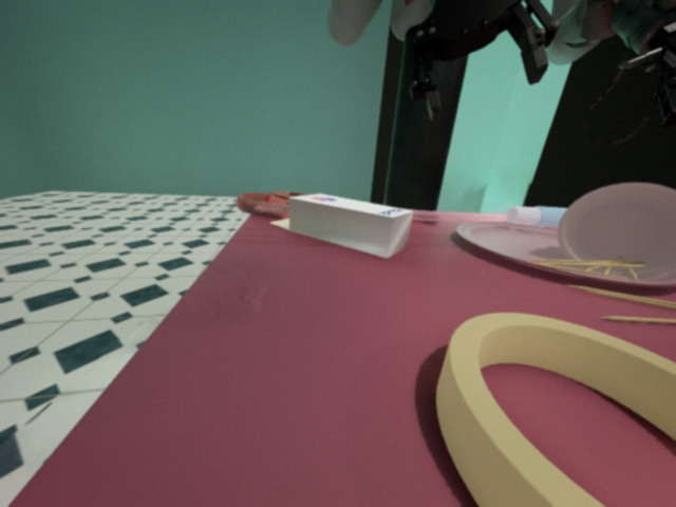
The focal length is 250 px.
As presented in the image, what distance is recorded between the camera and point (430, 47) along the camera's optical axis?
223 millimetres

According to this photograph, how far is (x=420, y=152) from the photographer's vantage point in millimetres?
521

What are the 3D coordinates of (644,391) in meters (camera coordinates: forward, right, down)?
(0.076, 0.094, 0.042)

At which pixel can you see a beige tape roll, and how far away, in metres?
(487, 474), 0.052 metres

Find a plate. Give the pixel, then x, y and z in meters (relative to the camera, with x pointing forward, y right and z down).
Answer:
(513, 236), at (0.267, 0.189, -0.019)

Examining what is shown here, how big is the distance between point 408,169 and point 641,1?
34.5 cm

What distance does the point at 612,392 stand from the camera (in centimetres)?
8.3

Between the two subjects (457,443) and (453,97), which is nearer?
(457,443)

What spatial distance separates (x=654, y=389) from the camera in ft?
0.245

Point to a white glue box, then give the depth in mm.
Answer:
(331, 212), 205 mm

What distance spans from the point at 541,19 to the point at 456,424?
0.954ft

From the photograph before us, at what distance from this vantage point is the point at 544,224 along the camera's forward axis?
0.325 meters

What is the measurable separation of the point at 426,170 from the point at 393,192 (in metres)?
0.083

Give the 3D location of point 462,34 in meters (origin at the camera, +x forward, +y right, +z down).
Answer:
(0.209, 0.104, -0.184)

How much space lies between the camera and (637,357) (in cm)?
7.7

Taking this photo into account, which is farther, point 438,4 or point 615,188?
point 438,4

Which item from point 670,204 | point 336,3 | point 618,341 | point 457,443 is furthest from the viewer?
point 336,3

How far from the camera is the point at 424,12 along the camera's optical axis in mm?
435

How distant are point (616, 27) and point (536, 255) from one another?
38.8 centimetres

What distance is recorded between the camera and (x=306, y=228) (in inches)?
8.85
